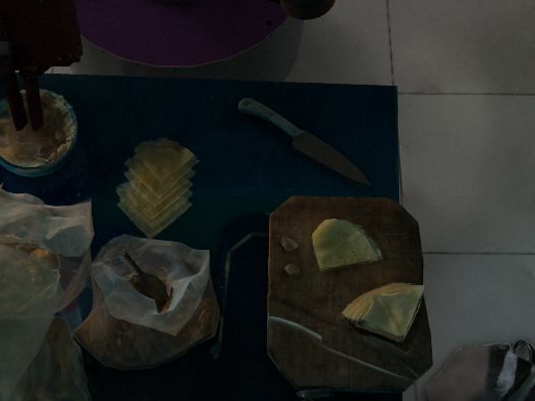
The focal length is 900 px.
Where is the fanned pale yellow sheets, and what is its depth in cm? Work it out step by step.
Position in the image: (161, 157)
Opposite edges: (147, 167), (176, 141)
Size in pixels = sqrt((176 - 147)^2 + (167 - 141)^2) = 39 px
Physical size ≈ 5.4 cm
Distance from the camera = focal length * physical size / size in pixels = 900 * 5.4 / 39 = 124.6 cm
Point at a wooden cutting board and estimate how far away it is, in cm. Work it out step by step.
Position in the image: (316, 346)
Opposite edges: (338, 196), (353, 391)
Size in pixels = sqrt((353 - 338)^2 + (391 - 196)^2) = 196 px
Physical size ≈ 24.4 cm
Distance from the camera = focal length * physical size / size in pixels = 900 * 24.4 / 196 = 112.0 cm
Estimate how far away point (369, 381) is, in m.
1.026
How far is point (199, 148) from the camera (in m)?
1.205
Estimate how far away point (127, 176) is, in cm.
118.9
